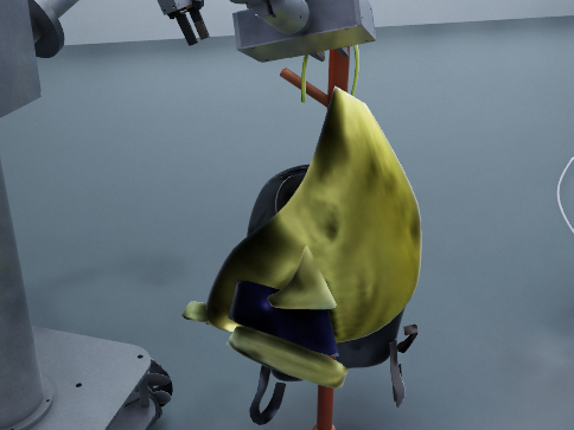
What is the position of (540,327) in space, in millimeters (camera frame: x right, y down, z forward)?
(772, 344, 2124)

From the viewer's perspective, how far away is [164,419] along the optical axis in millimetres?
1790

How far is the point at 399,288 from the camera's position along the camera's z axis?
1.080 m

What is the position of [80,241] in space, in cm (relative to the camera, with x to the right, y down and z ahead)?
(-74.4, 9.3, 257.7)

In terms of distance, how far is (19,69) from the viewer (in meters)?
1.177

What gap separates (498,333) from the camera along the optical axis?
2098mm

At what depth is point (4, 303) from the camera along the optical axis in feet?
4.118

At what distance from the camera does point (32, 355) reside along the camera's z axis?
1359mm

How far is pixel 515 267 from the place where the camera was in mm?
2430

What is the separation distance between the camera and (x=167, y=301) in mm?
2244

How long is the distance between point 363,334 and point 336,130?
354 mm

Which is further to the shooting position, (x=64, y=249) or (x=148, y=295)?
(x=64, y=249)

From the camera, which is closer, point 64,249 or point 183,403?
point 183,403

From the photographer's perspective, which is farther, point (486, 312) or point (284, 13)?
point (486, 312)

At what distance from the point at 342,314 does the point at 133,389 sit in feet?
1.869

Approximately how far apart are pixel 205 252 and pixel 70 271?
45.3 cm

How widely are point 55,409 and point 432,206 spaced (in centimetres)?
181.2

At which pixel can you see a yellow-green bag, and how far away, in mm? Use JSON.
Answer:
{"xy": [304, 278], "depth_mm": 1056}
